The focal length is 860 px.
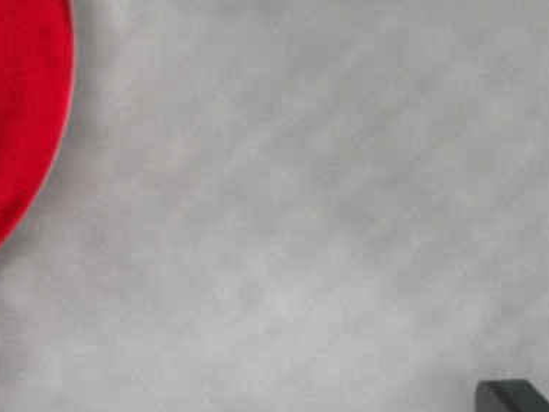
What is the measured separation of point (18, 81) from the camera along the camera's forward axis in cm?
12.6

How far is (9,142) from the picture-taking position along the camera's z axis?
12.8 centimetres

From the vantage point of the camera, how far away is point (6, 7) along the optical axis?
0.12m

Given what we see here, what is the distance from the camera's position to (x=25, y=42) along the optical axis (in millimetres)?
125

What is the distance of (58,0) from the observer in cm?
12.4

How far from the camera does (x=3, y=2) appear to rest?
123 mm

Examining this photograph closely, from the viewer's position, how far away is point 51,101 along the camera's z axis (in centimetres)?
12.8
